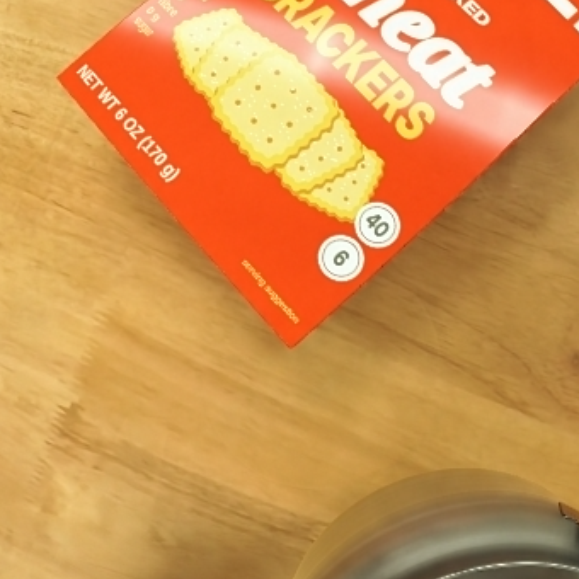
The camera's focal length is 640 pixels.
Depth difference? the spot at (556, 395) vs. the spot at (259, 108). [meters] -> approximately 0.050 m
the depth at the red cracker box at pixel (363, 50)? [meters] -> approximately 0.217 m
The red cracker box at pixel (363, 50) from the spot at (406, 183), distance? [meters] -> approximately 0.051 m
